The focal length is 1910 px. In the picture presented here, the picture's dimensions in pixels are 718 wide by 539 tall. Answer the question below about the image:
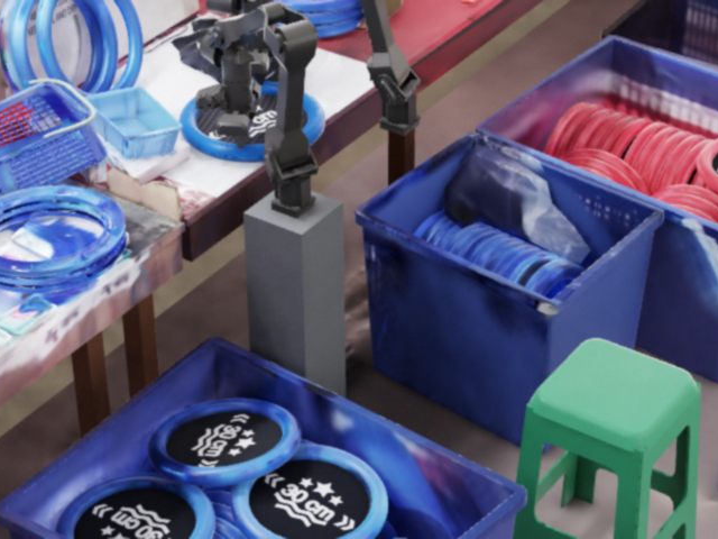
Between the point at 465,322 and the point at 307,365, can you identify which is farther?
the point at 465,322

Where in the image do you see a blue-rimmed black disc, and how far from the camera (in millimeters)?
[195, 456], 3734 millimeters

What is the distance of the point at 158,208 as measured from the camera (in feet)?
12.218

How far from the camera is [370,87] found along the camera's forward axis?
13.570 feet

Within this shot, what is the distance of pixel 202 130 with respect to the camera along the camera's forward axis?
3949 mm

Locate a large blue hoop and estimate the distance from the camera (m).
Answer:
[98,88], 4.058 m

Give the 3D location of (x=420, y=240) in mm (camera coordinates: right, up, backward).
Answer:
(134, 63, -4194)

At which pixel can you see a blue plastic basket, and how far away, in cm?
(35, 168), 380.7 cm

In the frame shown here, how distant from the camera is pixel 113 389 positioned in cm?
448.6

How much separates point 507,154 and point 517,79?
1.237 meters

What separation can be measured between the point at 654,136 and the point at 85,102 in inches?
66.62

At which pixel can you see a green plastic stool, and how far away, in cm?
(592, 403), 368.9 cm

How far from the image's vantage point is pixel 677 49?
17.745ft

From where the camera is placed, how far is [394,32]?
14.275 feet

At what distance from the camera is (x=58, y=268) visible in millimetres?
3442

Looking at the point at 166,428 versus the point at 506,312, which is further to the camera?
the point at 506,312

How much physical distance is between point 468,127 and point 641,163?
0.822 metres

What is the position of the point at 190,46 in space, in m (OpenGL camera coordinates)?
(-0.376, 0.495, -4.261)

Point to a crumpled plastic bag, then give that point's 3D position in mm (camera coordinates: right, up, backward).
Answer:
(497,195), at (326, 173, -4496)

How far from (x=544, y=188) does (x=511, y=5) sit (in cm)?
46.1

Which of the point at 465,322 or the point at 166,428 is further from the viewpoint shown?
the point at 465,322

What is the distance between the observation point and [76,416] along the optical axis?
14.450 feet
